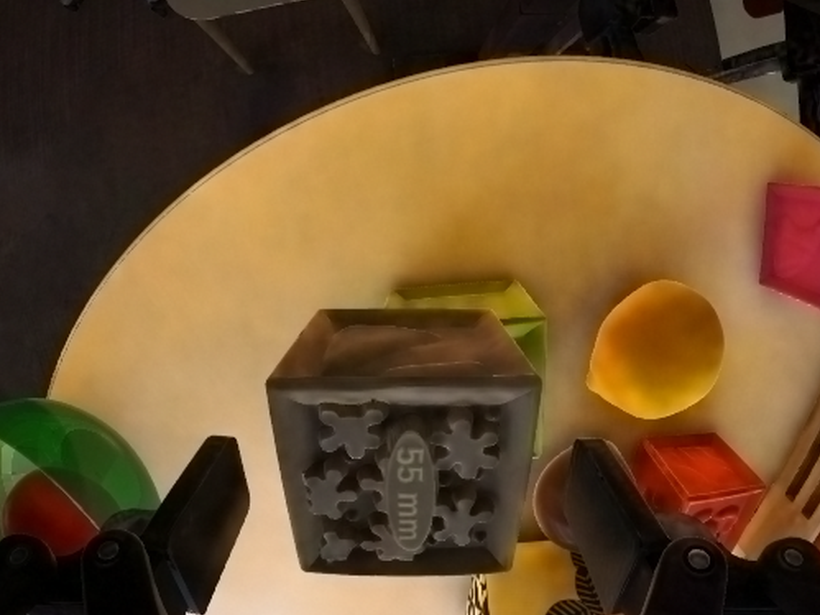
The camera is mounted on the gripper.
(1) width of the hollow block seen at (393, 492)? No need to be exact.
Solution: 5 centimeters
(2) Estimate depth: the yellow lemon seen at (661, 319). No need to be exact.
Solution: 15 centimeters
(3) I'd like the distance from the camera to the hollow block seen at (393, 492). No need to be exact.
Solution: 9 centimeters
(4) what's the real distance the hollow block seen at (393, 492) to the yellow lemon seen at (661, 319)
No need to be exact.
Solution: 12 centimeters
